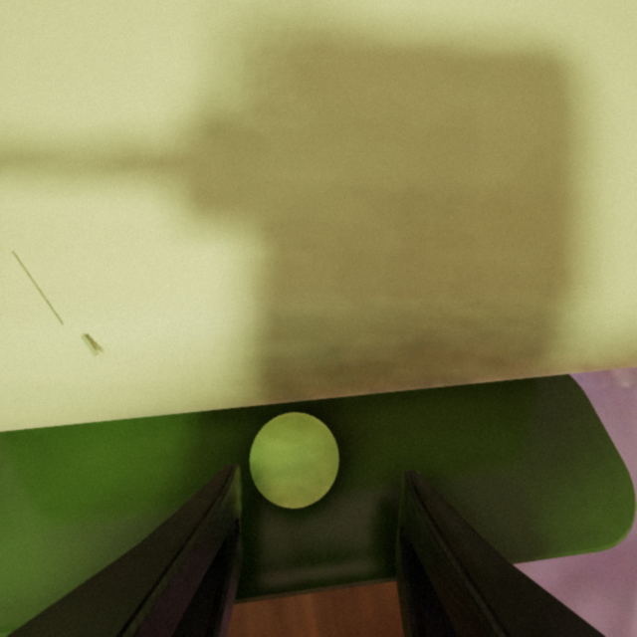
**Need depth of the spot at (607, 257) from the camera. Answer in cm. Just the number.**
6.0

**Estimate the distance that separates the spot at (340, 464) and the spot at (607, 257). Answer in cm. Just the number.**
8.4

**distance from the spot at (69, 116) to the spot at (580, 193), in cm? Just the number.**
8.1

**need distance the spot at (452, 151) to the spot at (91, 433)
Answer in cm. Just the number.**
12.4

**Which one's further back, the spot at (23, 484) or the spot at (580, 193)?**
spot at (23, 484)

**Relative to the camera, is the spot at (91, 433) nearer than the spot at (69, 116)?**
no

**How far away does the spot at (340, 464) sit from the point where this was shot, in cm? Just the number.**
11.0

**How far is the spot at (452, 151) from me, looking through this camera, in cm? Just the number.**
5.9

